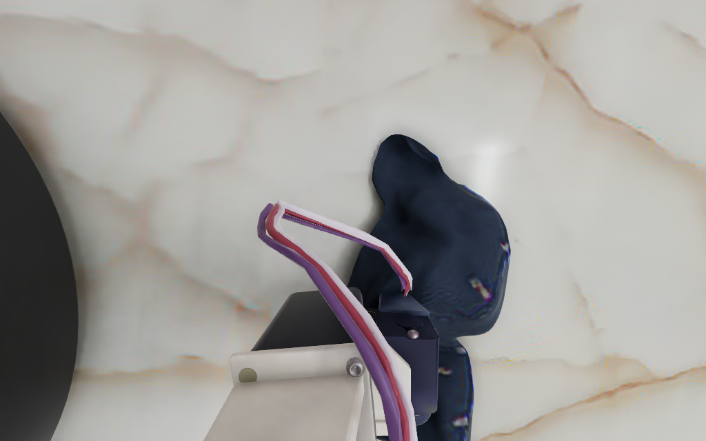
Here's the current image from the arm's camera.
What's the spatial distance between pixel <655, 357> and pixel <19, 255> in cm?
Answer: 39.5 cm.
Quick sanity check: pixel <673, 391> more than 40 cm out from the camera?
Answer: No.
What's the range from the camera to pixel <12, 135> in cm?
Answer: 12.6 cm.
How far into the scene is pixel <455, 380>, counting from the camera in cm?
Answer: 16.7 cm.
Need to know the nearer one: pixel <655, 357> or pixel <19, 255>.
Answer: Pixel <19, 255>.
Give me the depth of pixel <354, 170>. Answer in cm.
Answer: 16.5 cm.
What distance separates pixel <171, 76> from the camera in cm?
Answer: 15.2 cm.
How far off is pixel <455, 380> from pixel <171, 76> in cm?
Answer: 25.7 cm.
